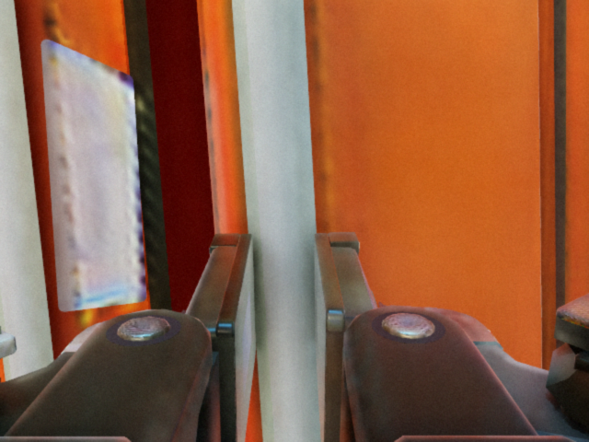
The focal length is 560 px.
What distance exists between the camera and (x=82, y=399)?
0.133ft

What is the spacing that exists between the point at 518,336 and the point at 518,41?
0.074m

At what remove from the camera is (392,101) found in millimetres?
123

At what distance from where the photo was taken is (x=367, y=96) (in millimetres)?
120

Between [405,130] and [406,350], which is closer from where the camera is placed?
[406,350]

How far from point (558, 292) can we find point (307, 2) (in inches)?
5.08

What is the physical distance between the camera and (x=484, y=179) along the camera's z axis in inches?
5.32

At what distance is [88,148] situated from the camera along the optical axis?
0.481 ft

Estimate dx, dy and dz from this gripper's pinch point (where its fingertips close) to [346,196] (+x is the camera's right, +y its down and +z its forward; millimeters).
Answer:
(13, -17, 21)

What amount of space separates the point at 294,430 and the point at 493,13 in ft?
0.341

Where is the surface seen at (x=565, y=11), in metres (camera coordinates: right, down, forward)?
(0.085, -0.065, 0.174)

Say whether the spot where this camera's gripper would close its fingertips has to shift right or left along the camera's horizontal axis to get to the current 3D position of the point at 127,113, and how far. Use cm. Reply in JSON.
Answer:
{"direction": "left", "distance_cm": 4.3}

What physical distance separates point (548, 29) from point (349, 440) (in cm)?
12.6

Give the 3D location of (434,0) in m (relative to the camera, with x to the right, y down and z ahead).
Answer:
(0.032, -0.049, 0.125)

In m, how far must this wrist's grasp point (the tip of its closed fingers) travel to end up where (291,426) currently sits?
0.024

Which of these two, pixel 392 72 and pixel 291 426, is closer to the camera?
pixel 291 426

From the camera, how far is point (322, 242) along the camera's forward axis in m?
0.088

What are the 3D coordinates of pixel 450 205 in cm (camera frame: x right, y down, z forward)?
(3.7, -0.4, 13.2)

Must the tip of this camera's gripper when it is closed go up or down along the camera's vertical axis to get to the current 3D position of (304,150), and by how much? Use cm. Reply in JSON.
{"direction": "up", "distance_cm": 2.4}

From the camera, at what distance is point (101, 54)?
0.481 ft

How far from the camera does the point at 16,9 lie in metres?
0.138

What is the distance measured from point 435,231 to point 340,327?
0.076 meters

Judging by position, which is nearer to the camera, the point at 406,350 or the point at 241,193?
the point at 406,350

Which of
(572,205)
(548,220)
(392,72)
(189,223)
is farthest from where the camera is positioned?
(189,223)

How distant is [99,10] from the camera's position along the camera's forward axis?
0.146 meters

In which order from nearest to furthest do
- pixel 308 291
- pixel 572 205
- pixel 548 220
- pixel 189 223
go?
pixel 308 291 < pixel 548 220 < pixel 572 205 < pixel 189 223

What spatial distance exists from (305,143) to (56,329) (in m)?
0.093
